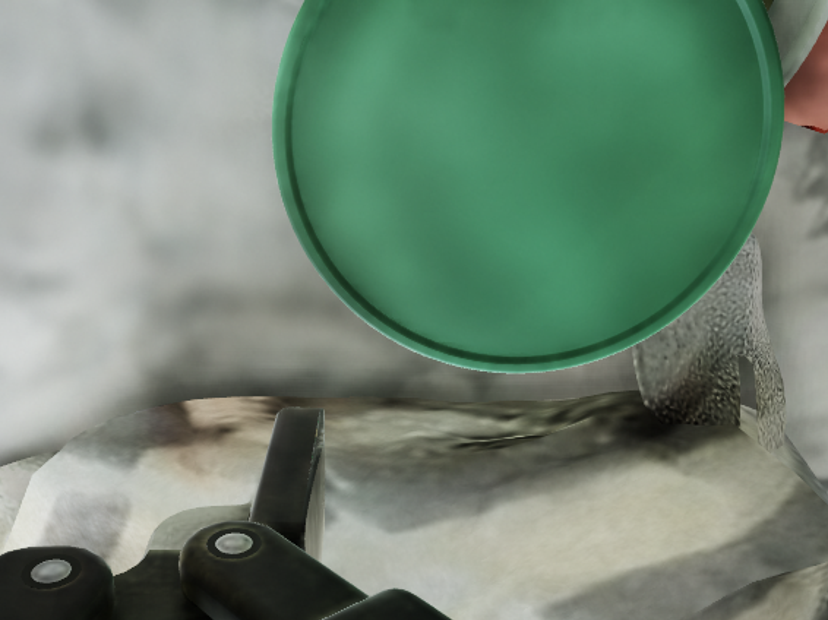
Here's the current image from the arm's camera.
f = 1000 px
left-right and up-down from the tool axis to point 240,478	left by 0.069 m; down by 0.043 m
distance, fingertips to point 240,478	0.103 m
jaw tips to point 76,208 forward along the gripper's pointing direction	0.103 m
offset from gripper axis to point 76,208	left by 0.112 m; up by 0.015 m
